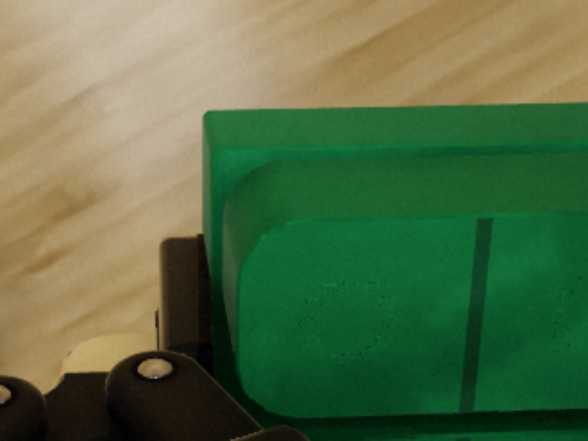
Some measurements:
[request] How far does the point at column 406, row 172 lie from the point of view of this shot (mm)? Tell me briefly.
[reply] About 139 mm.
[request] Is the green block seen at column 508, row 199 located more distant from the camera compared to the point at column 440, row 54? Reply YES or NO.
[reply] NO
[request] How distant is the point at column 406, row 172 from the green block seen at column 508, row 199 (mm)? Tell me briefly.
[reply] Around 14 mm.
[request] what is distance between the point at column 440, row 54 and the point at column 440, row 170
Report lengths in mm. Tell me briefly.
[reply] 97 mm or so.
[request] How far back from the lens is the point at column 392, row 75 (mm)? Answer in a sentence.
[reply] I'd estimate 232 mm.
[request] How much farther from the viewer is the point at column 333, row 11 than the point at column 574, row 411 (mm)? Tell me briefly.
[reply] Just about 78 mm.
